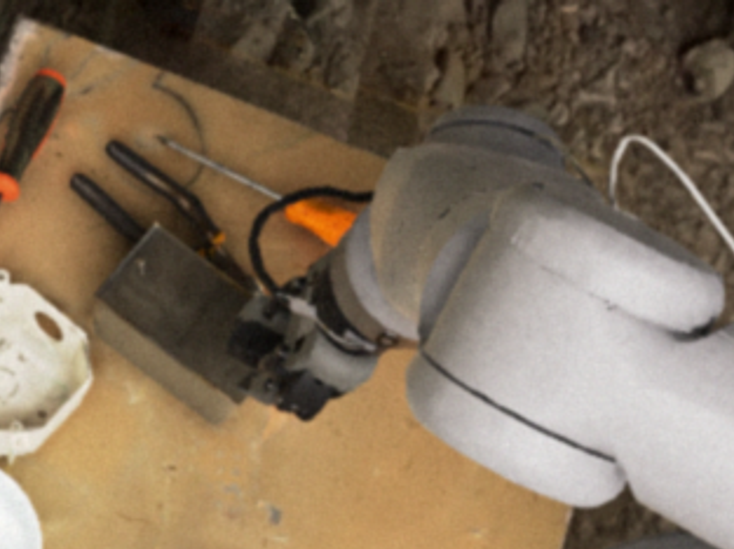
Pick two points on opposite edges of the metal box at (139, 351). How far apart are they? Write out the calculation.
Actual size ≈ 10.2 cm
Endpoints: (91, 315), (227, 418)
Size in pixels = √((227 − 91)² + (418 − 315)²) = 171 px
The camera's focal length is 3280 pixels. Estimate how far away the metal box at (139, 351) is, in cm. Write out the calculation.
Depth = focal length × actual size ÷ size in pixels = 3280 × 10.2 ÷ 171 = 195.6 cm
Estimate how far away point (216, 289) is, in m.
1.949
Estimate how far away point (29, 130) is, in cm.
199.8
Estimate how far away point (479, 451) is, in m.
1.321
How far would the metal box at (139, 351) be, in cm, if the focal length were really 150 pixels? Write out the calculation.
Depth = focal length × actual size ÷ size in pixels = 150 × 10.2 ÷ 171 = 8.9 cm
